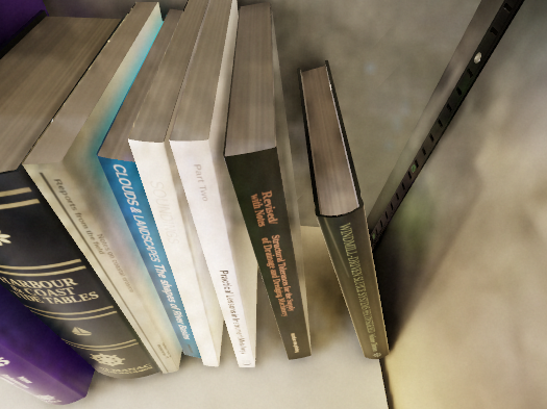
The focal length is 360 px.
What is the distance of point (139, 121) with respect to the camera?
0.472 feet

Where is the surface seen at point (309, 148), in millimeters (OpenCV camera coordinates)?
(22, -32, 211)

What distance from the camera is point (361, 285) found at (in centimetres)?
22.1

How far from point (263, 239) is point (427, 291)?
0.542 ft

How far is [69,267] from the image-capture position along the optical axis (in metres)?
0.177

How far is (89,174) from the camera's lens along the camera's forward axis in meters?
0.153

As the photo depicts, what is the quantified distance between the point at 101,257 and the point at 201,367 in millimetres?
179

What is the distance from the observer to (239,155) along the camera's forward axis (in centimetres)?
14.6

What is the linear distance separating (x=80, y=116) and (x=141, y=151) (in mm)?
38

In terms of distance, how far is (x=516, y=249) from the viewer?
19.3 cm

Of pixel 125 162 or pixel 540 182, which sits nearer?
pixel 125 162

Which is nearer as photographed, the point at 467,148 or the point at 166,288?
the point at 166,288

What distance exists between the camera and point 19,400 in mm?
277

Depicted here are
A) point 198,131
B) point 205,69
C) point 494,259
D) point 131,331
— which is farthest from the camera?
point 131,331

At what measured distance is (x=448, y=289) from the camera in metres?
0.249

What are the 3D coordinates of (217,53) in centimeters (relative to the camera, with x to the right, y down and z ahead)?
(-2.6, -7.2, 17.9)

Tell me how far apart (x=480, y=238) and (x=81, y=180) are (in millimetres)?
226
